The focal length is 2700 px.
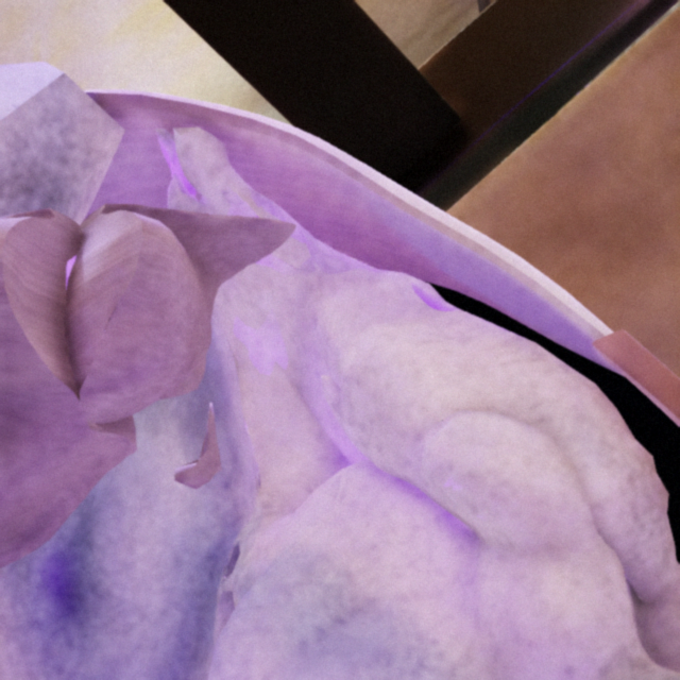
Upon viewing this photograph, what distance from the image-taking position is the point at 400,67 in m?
1.679

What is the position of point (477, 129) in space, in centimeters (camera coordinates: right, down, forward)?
(8.9, -13.7, 175.2)

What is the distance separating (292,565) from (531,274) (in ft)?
0.399

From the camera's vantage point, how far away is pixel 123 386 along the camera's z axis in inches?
30.18

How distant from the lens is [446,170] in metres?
1.751

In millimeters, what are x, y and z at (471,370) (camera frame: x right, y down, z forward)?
(42, 10, 868)

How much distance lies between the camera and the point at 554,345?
3.279ft

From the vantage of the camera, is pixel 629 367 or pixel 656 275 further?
pixel 656 275

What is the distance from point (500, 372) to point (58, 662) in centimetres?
21.2

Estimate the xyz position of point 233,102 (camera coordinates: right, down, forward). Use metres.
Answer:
(-0.078, -0.174, 1.976)

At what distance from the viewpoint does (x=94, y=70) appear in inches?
80.50

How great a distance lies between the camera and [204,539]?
0.971 meters

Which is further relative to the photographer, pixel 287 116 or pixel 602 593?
pixel 287 116

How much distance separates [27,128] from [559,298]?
20.5cm

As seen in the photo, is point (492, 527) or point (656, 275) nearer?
point (492, 527)

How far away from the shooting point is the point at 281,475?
3.134ft

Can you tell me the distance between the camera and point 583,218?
1276mm

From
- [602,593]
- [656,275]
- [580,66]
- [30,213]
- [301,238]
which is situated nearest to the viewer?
[30,213]

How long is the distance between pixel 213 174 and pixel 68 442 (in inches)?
7.00

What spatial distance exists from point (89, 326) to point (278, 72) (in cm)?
87.8

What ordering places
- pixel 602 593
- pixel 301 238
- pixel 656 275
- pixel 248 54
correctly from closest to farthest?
pixel 602 593
pixel 301 238
pixel 656 275
pixel 248 54

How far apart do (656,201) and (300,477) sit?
0.364 metres

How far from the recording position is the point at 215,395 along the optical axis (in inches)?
38.56
